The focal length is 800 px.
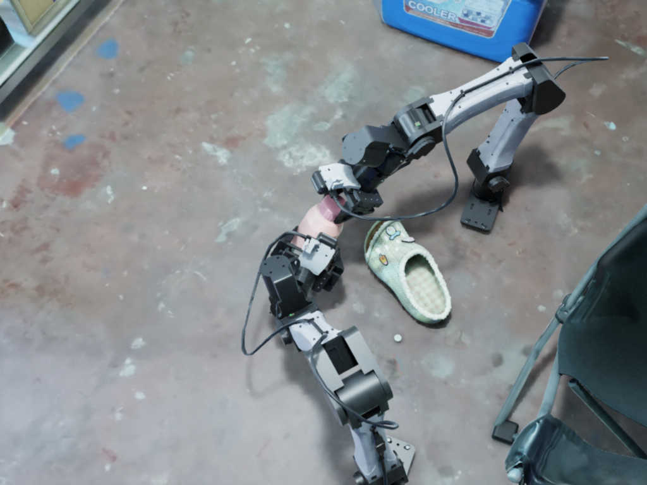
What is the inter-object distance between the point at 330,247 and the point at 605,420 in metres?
0.57

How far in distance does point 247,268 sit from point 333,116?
44.3 centimetres

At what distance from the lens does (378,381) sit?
1214 mm

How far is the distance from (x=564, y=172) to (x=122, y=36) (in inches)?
45.22

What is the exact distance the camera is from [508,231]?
5.828 ft

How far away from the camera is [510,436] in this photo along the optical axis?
1.56 metres

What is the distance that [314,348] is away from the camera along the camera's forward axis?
118.0cm

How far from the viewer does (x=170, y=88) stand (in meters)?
1.97

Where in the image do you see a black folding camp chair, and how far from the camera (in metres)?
(598,307), 1.346 metres

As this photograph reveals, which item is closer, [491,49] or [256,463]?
[256,463]

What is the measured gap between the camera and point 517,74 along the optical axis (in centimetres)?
139.4

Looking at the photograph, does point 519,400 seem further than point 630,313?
Yes

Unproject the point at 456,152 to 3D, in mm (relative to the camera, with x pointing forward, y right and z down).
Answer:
(1869, 311, -211)

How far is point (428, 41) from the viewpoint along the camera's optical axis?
2014 mm

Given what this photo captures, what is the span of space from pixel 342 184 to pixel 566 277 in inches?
23.53

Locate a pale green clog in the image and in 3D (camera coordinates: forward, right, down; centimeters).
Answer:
[403,277], at (163.5, 16.4, 7.2)

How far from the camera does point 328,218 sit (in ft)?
5.08

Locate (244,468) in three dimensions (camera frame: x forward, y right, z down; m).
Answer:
(1.563, -0.155, 0.442)

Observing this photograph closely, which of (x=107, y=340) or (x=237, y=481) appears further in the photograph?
(x=107, y=340)
